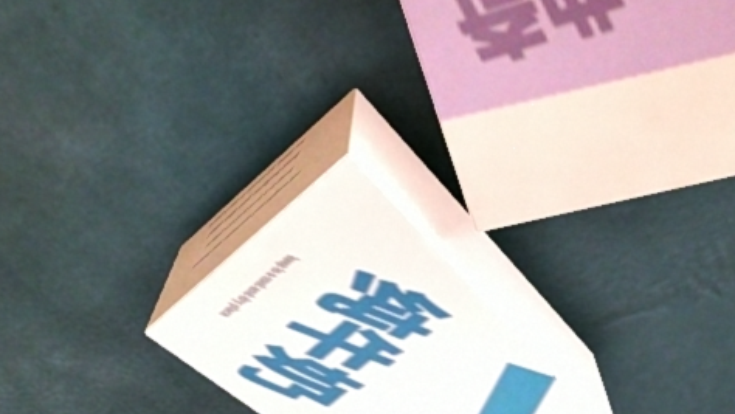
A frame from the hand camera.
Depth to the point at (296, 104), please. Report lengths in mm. 199
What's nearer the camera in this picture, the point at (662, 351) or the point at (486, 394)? point at (486, 394)
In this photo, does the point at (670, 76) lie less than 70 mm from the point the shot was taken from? No.
